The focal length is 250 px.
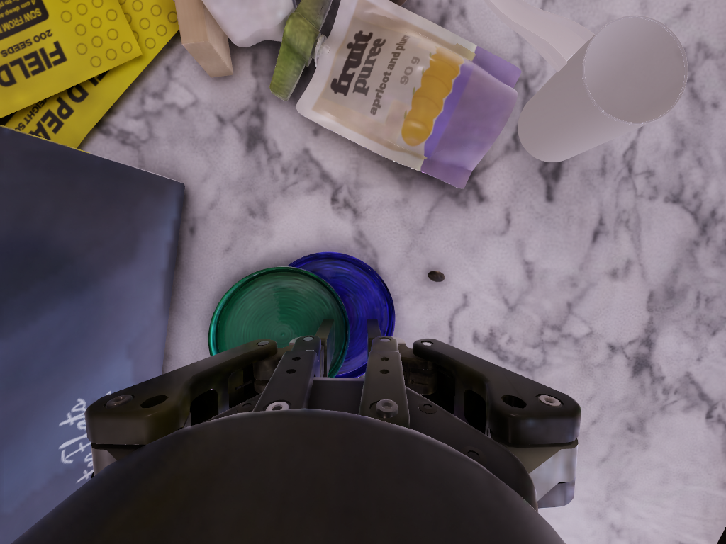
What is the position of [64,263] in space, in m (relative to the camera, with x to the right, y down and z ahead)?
(-0.117, -0.003, 0.097)

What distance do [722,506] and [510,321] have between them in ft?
0.69

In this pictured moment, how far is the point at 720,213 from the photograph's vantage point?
162 mm

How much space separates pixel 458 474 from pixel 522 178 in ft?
0.60

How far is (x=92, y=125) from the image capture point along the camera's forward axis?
0.15 metres

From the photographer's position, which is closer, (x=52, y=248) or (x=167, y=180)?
(x=52, y=248)

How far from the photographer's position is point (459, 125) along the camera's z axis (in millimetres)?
130

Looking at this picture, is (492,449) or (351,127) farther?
(351,127)

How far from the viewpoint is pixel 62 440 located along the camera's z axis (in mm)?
105

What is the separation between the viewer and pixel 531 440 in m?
0.06

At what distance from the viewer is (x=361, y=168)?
0.524 feet

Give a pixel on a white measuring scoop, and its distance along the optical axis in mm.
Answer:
[595,95], 146 mm

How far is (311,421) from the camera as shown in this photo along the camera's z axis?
0.03 meters

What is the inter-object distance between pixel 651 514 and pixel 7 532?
361 mm

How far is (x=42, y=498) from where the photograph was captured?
10.1 centimetres

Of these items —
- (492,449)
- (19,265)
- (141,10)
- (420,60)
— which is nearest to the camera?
(492,449)

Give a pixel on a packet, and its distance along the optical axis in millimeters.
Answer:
(458,86), 126 millimeters

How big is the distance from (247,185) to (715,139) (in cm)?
30.4

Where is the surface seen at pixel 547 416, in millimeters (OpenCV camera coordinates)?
(46, 36, 62)
